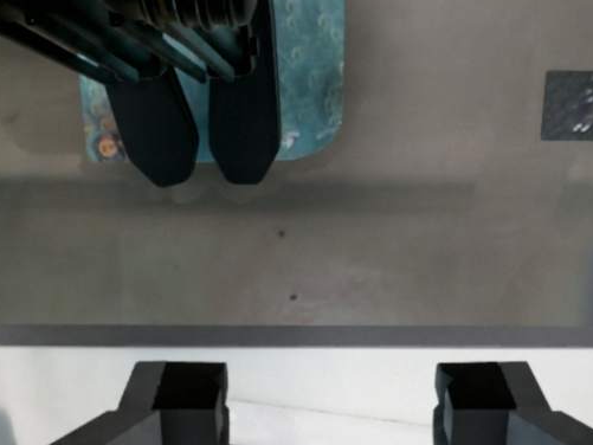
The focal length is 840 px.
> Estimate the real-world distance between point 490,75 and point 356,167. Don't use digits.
twenty centimetres
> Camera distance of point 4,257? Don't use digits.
one hundred thirteen centimetres
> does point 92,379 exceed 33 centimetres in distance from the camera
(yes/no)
yes
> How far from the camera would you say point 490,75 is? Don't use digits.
one hundred four centimetres
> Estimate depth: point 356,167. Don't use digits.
one hundred eight centimetres
